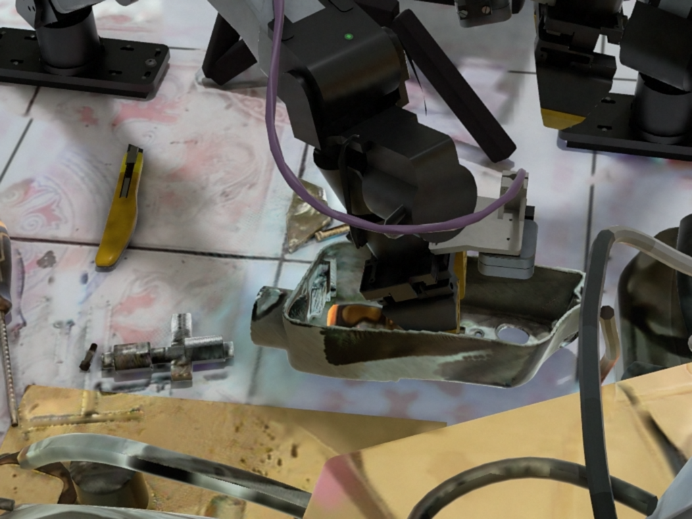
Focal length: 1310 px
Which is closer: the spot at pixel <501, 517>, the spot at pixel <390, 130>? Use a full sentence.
Of the spot at pixel <501, 517> and the spot at pixel <390, 130>, nearest the camera position is the spot at pixel <501, 517>.
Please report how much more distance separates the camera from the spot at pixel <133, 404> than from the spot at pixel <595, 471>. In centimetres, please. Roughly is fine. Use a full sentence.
Relative to the camera, the spot at pixel <133, 404> is deeper than the spot at pixel <595, 471> by 65 cm.
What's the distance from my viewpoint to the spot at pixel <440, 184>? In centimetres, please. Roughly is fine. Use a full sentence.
In camera coordinates, the spot at pixel <440, 184> has a depth of 88 cm.
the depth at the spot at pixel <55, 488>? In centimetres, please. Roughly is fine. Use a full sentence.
The picture puts the spot at pixel <55, 488> at a depth of 104 cm.
